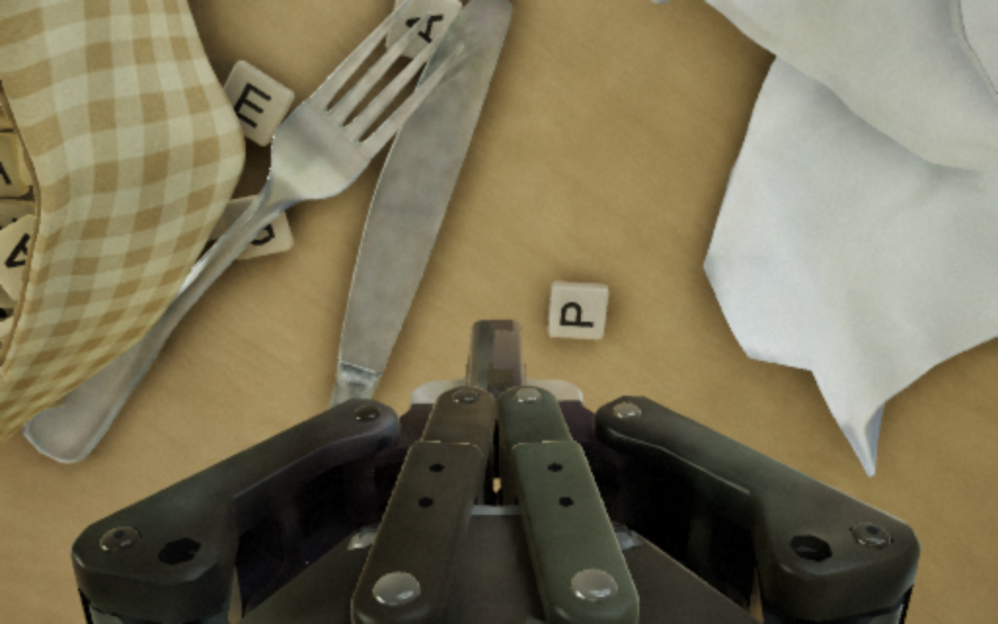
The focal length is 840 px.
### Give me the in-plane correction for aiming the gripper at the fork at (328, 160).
52 mm to the left and 32 mm up, then it's aligned.

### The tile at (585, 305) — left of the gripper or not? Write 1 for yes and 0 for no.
0

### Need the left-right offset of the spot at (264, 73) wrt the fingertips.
70 mm to the left, roughly.

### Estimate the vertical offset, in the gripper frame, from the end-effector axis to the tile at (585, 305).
In the gripper frame, the vertical correction needed to align with the tile at (585, 305) is 15 mm down.

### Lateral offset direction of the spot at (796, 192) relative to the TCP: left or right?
Right, I think.

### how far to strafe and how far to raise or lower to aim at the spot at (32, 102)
Jog 113 mm to the left and 58 mm up.

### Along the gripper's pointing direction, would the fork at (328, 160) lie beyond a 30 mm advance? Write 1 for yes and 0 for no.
1

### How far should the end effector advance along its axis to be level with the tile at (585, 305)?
It's 69 mm.

